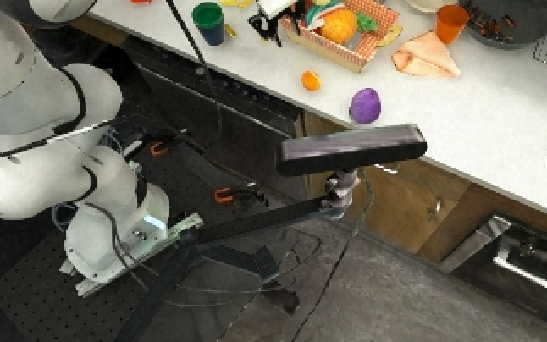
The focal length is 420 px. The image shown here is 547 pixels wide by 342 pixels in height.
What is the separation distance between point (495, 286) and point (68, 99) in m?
1.399

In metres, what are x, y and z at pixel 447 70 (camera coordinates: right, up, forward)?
(0.454, 0.262, 1.017)

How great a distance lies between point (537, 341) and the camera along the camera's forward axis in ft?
5.028

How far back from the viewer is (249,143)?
1.427 metres

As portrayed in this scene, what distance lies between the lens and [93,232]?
0.843m

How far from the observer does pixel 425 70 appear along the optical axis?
103.3 cm

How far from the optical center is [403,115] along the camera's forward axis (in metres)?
0.992

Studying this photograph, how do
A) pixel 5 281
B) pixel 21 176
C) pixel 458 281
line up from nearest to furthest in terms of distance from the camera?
pixel 21 176 → pixel 5 281 → pixel 458 281

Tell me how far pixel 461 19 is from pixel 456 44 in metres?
0.067

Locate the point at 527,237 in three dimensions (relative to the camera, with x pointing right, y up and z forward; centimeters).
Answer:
(63.7, -16.3, 100.0)

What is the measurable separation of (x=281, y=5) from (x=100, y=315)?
720mm

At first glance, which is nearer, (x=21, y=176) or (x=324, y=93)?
(x=21, y=176)

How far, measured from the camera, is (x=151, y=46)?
4.093 ft

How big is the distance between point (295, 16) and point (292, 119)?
0.280m

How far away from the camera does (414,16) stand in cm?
112.1

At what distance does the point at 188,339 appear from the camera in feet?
2.920

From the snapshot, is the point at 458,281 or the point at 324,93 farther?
the point at 458,281
